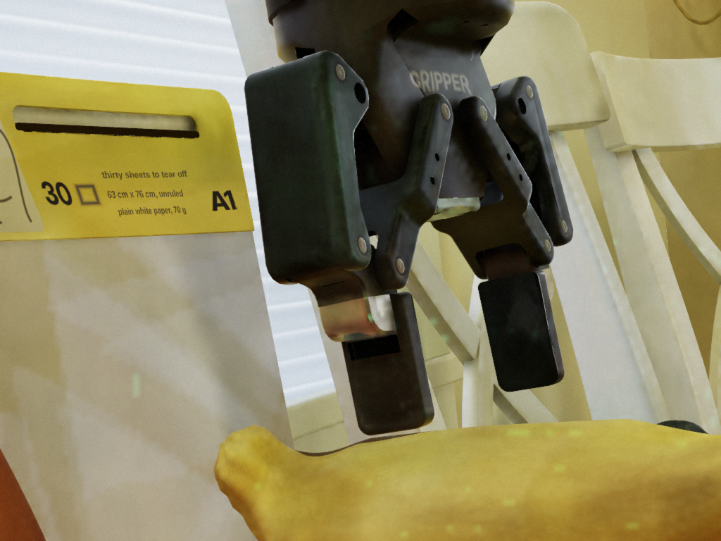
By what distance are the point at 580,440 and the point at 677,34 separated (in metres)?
1.69

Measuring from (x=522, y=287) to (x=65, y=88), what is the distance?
0.37 m

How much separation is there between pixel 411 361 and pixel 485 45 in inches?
4.86

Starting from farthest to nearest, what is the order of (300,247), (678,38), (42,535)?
(678,38), (42,535), (300,247)

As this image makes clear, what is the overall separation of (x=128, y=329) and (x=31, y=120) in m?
0.12

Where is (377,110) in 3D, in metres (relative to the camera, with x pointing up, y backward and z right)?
(0.045, -0.416, 0.005)

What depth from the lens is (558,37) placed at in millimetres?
1053

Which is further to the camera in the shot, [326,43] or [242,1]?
[242,1]

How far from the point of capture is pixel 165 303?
80.7cm

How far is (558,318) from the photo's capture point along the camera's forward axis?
1.65 m

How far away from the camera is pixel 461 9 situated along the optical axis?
1.399 ft

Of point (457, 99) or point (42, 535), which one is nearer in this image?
point (457, 99)

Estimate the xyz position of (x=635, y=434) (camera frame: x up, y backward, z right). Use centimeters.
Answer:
(-4.6, -41.6, 7.8)

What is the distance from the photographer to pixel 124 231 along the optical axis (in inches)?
31.12

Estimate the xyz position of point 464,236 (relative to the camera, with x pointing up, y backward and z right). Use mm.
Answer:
(11, -486, 34)

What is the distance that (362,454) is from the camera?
1.511ft

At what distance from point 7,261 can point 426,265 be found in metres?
0.26

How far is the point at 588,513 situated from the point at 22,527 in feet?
0.63

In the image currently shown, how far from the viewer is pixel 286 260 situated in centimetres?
38.9

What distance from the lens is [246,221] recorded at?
87.7cm

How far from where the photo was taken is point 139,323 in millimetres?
787

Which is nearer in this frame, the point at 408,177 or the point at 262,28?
the point at 408,177

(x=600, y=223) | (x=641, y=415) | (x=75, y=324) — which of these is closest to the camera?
(x=75, y=324)
